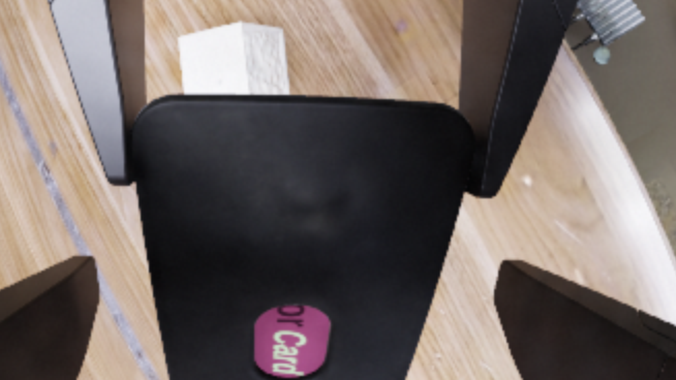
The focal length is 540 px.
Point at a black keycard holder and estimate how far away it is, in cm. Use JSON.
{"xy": [290, 164], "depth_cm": 9.8}
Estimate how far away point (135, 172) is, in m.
0.099
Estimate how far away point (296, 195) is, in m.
0.102
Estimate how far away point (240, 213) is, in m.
0.105
